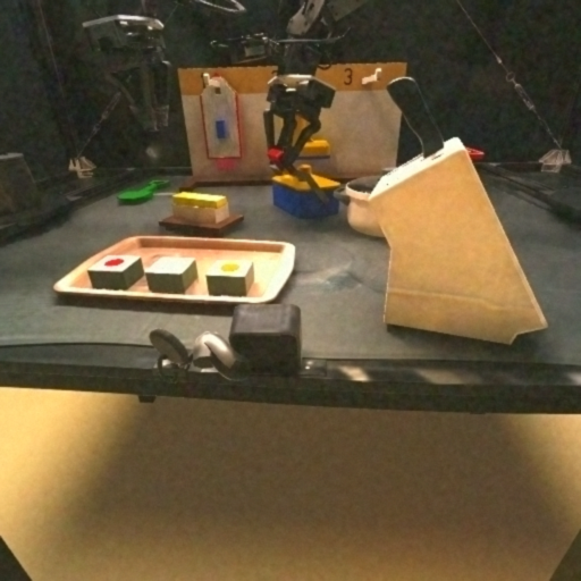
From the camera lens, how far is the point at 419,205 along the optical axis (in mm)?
236

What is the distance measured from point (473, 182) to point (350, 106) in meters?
0.64

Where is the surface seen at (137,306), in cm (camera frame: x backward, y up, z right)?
(-32.7, -1.5, -13.9)

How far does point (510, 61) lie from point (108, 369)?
97.5 centimetres

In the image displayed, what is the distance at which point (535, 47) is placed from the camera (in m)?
0.77

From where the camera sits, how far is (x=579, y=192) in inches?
21.35

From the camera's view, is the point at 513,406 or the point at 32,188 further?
the point at 32,188

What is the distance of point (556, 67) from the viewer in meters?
0.78

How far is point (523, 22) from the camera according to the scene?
29.45 inches

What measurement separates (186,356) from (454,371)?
0.18 metres

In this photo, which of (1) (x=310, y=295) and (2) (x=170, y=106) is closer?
(1) (x=310, y=295)

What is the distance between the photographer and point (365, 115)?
0.78m

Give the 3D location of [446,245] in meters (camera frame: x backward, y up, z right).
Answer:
(-0.241, 0.030, 0.105)

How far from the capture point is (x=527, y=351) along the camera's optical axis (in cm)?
25.7

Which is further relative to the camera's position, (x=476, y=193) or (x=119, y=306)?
(x=119, y=306)

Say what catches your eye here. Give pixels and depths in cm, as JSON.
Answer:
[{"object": "knife block", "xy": [441, 192], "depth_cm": 22.8}, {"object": "toy", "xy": [300, 200], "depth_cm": 54.4}]

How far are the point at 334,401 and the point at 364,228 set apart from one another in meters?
0.28

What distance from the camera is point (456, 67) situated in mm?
793
